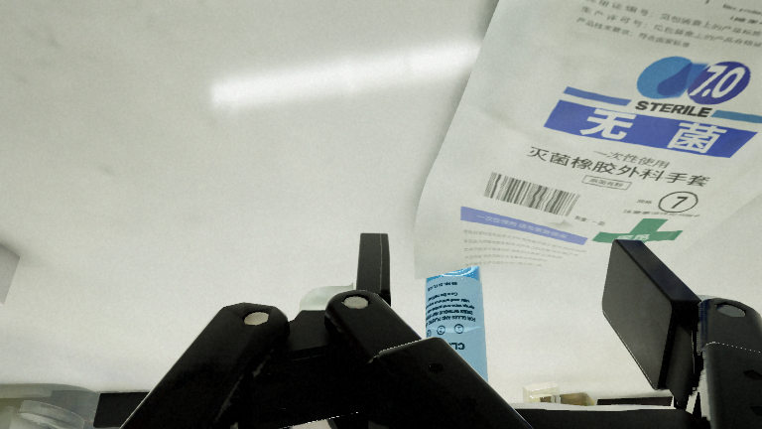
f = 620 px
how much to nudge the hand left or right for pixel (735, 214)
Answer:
The lateral shift required before the jaws line up with pixel (735, 214) is 135 mm right.
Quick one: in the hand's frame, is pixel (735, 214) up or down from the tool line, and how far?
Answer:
For the arm to point straight at pixel (735, 214), its up/down shift in the end effector's frame is 29 mm down.
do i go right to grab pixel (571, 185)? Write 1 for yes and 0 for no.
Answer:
1
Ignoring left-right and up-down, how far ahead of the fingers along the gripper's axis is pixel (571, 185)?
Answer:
For the fingertips to be even with pixel (571, 185), the arm must advance 84 mm.
